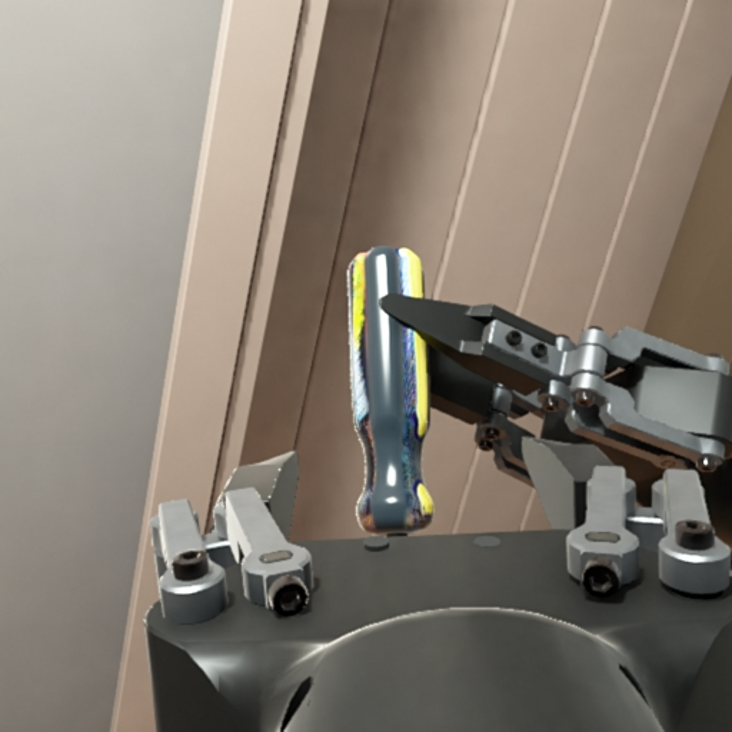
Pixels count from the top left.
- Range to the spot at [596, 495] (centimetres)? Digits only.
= 13.7
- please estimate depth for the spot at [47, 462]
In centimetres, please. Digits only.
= 33.9
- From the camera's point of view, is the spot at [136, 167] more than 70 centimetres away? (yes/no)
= no
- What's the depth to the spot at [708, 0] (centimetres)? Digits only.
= 59.7
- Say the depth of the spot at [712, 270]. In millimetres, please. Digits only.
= 660
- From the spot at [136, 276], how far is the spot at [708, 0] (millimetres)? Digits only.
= 520
